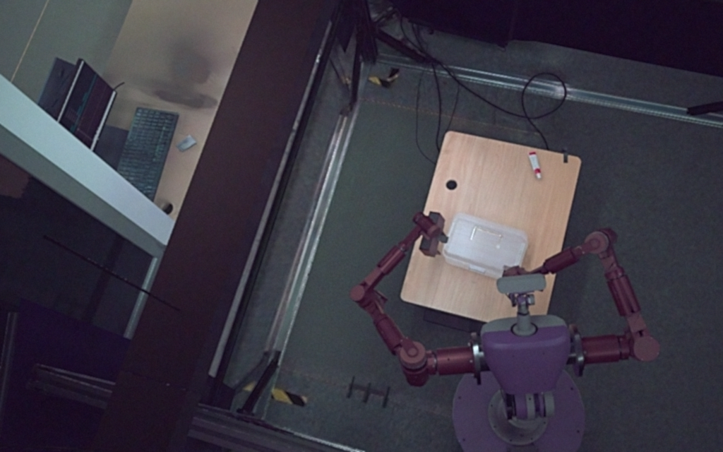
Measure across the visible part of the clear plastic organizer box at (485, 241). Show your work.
True size ≈ 21.4 cm
Edges: (476, 272), (492, 221)
Size in pixels = √((492 − 476)² + (272 − 221)²) = 53 px
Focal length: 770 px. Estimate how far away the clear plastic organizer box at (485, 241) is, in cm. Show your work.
Distance from the camera = focal length × true size ÷ size in pixels = 770 × 21.4 ÷ 53 = 310.9 cm
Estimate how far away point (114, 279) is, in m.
2.751
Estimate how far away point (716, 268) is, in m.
3.673
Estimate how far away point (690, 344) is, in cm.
358.5
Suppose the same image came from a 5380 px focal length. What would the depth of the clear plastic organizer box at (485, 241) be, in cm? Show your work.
Distance from the camera = focal length × true size ÷ size in pixels = 5380 × 21.4 ÷ 53 = 2172.3 cm
